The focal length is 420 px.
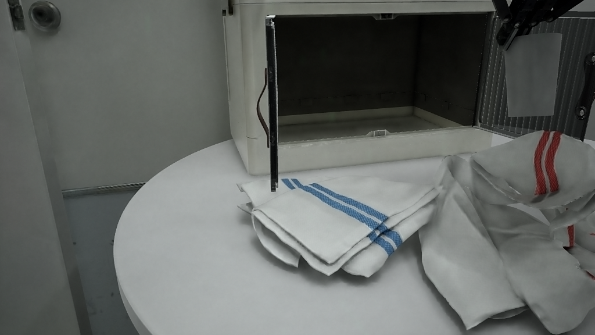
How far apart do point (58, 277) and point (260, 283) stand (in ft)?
1.842

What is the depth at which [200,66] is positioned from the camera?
99.1 cm

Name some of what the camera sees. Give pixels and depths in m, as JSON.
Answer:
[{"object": "white towel", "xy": [325, 228], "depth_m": 0.437}, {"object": "cup", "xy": [536, 81], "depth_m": 0.524}]

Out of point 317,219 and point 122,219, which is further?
point 122,219

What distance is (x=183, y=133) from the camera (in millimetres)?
1036

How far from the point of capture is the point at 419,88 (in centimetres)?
102.1

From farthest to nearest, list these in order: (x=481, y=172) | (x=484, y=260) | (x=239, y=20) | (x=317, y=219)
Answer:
(x=239, y=20) → (x=481, y=172) → (x=317, y=219) → (x=484, y=260)

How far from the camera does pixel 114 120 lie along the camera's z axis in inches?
39.40

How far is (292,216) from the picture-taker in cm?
45.3

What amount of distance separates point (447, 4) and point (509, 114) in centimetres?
23.6

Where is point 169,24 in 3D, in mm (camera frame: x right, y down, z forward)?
(-287, -322, 951)

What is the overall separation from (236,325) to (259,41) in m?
0.422

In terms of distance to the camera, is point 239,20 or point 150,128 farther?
point 150,128

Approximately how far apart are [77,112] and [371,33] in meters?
0.705

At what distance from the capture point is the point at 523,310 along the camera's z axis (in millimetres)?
375

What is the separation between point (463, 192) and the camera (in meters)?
0.449

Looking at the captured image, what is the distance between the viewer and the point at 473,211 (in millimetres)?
430

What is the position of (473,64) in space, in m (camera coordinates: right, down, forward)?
(0.343, -0.200, 0.824)
